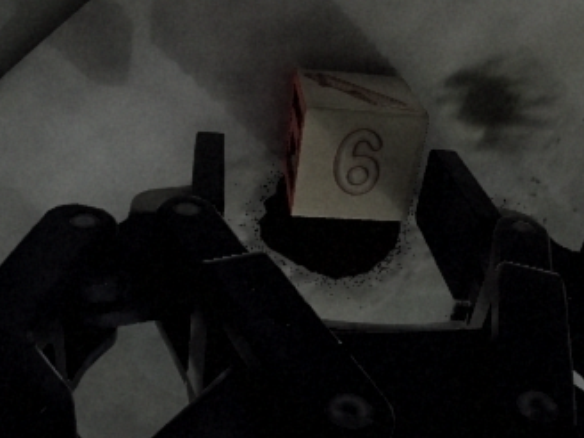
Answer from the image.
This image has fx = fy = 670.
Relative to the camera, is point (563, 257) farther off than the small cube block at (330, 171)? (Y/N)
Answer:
N
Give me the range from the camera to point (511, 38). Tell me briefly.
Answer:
From the lens, point (511, 38) is about 179 mm away.
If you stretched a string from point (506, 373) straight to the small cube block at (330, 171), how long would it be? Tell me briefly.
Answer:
Going straight from point (506, 373) to the small cube block at (330, 171) covers 83 mm.
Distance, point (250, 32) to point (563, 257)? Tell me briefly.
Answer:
In the real scene, point (250, 32) and point (563, 257) are separated by 95 mm, point to point.
